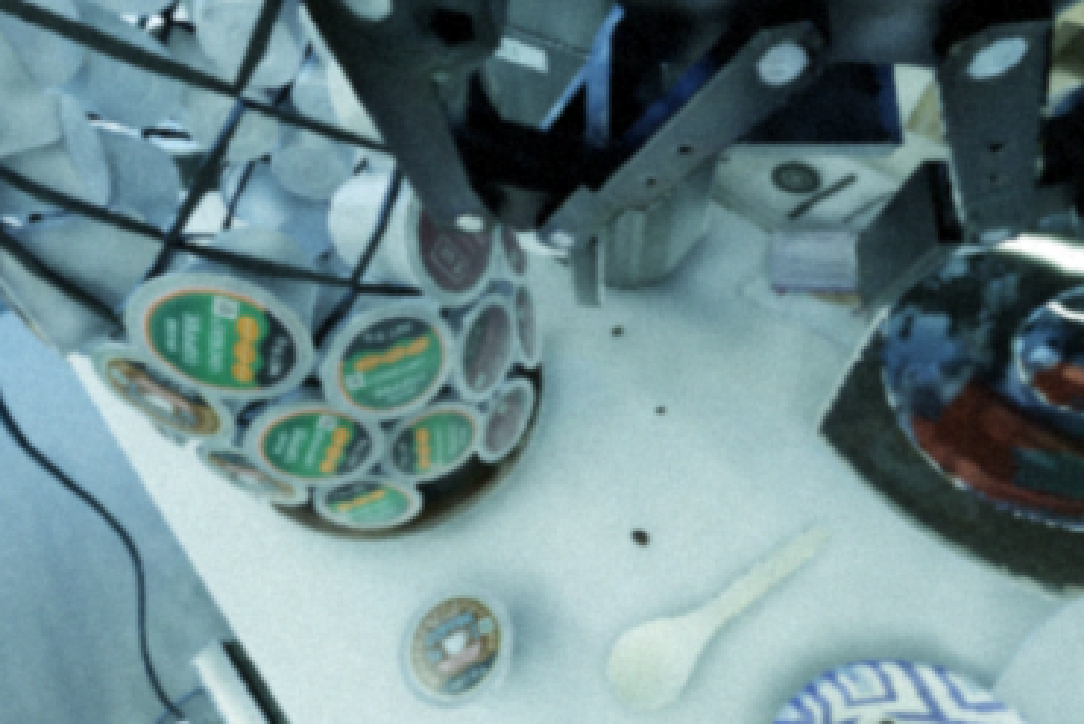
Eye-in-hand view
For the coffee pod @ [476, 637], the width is 5.1 cm.
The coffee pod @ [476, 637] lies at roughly 24.3 cm from the camera.
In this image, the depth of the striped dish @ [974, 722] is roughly 24.0 cm.
